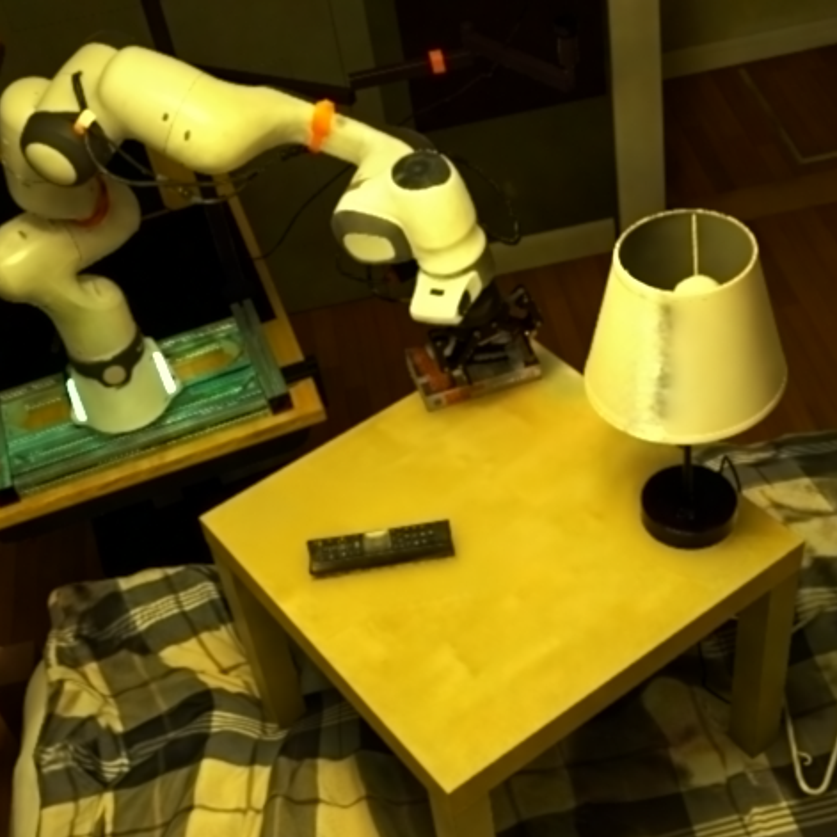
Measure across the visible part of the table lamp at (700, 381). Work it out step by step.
Actual size ≈ 21.0 cm
Opposite edges: (590, 353), (777, 401)
Apparent size = √((777 − 590)² + (401 − 353)²) = 193 px
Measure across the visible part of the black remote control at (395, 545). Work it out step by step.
Actual size ≈ 17.9 cm
Opposite edges: (309, 558), (451, 537)
Apparent size = √((451 − 309)² + (558 − 537)²) = 144 px
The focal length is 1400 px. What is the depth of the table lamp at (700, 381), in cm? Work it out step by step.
Depth = focal length × actual size ÷ apparent size = 1400 × 21.0 ÷ 193 = 152.3 cm
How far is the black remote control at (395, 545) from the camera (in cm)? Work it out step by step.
Depth = focal length × actual size ÷ apparent size = 1400 × 17.9 ÷ 144 = 174.0 cm
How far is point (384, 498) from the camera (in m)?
1.837
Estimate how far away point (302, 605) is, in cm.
172.9
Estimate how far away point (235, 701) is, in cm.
215.1
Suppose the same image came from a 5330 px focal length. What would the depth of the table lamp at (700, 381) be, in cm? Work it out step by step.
Depth = focal length × actual size ÷ apparent size = 5330 × 21.0 ÷ 193 = 579.9 cm
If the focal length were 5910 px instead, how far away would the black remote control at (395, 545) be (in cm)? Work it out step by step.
Depth = focal length × actual size ÷ apparent size = 5910 × 17.9 ÷ 144 = 734.6 cm
